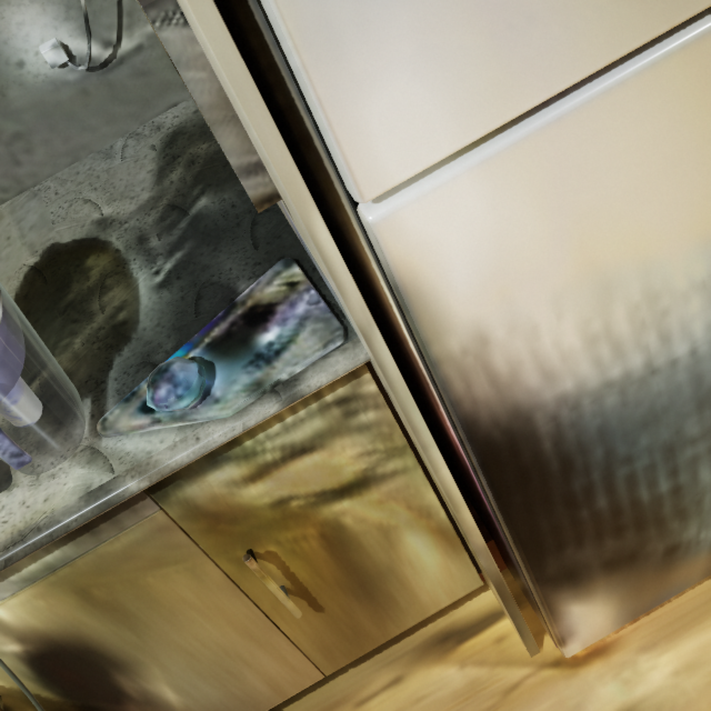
**Question:** Estimate the distance from the camera to the iridescent flat slab at (x=288, y=302). I need it in cm. No need to be exact. Tell me briefly.
**Answer:** I'd say 137cm.

**Question:** Depth of the point at (x=218, y=329) from the viewer? I need it in cm. No need to be exact. Tell me briefly.
**Answer:** 138cm, roughly.

**Question:** Which is nearer in depth, the point at (x=53, y=92) or the point at (x=229, y=340)? Tell me briefly.
**Answer:** the point at (x=229, y=340)

**Question:** How far is the point at (x=173, y=640) from where the picture was taken? I need it in cm. No need to be exact. Tell me briefly.
**Answer:** Close to 162cm.

**Question:** The point at (x=61, y=701) further away than the point at (x=241, y=433)? Reply YES or NO.
**Answer:** YES

